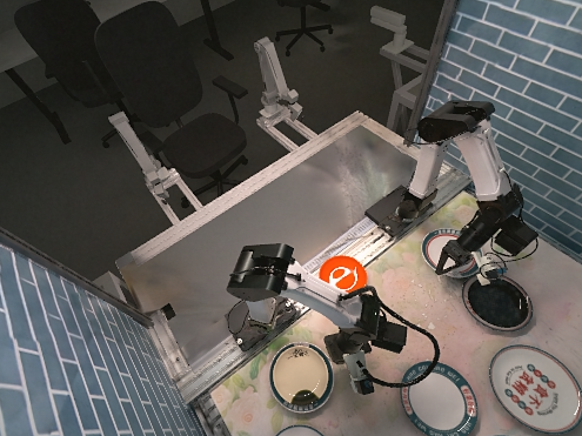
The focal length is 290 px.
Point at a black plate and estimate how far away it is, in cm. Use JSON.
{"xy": [514, 312], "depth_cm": 83.1}
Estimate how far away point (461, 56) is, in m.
0.889
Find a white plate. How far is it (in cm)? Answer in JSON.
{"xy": [441, 404], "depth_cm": 74.6}
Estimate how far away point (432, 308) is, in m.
0.876
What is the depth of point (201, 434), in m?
0.811
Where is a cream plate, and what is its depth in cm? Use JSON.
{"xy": [296, 366], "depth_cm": 83.4}
